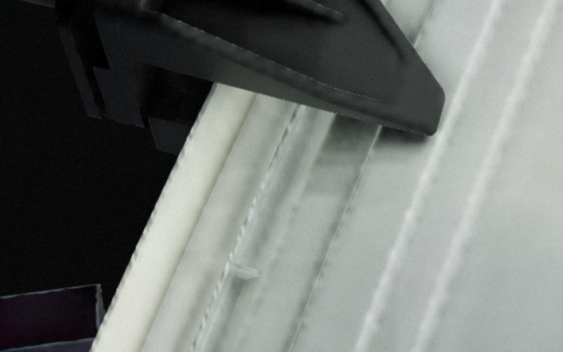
What distance separates the spot at (64, 320) from the camera? Use a full sentence. The spot at (64, 320) is at a depth of 59.1 cm.
depth from camera for the spot at (376, 275)
Use a full sentence. The spot at (376, 275) lies at roughly 35.9 cm from the camera.
Report the depth value at the spot at (471, 22). Use a full sentence. The depth of the spot at (471, 22) is 38.9 cm.
How much distance lies between the spot at (318, 222) and the spot at (471, 22), point to point? Use a full sentence. A straight line from the spot at (318, 222) to the spot at (471, 22) would be 6.7 cm long.
what depth is the spot at (313, 14) at
Use a full sentence. The z-distance from the camera to the spot at (313, 14) is 38.0 cm.
Roughly how far is the spot at (313, 14) from the spot at (483, 336) in the actual scene? Reply in plain English. Straight-line distance, the spot at (313, 14) to the spot at (483, 336): 9.1 cm.
What distance is the spot at (308, 40) from the camera at? Use a full sentence. The distance from the camera to the spot at (308, 40) is 37.9 cm.
